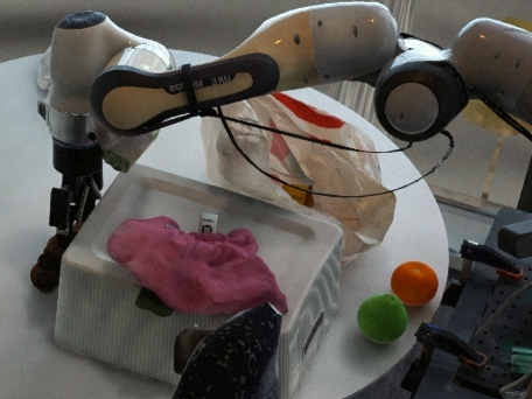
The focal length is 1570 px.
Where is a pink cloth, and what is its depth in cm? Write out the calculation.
Location: (230, 279)
Endpoints: (108, 253), (276, 280)
Apparent size = sqrt((276 - 108)^2 + (280 - 253)^2) = 170 px
Physical size: about 24.0 cm
Depth = focal length * physical size / apparent size = 1570 * 24.0 / 170 = 221.6 cm
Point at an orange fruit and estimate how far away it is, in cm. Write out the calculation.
Location: (413, 285)
Endpoints: (391, 283), (438, 283)
Apparent size = 438 - 391 = 47 px
Physical size: about 7.4 cm
Depth = focal length * physical size / apparent size = 1570 * 7.4 / 47 = 247.2 cm
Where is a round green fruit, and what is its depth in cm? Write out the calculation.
Location: (385, 312)
Endpoints: (357, 317), (407, 317)
Apparent size = 407 - 357 = 50 px
Physical size: about 7.6 cm
Depth = focal length * physical size / apparent size = 1570 * 7.6 / 50 = 238.6 cm
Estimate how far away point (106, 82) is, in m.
2.137
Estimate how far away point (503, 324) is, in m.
2.377
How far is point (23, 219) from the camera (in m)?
2.592
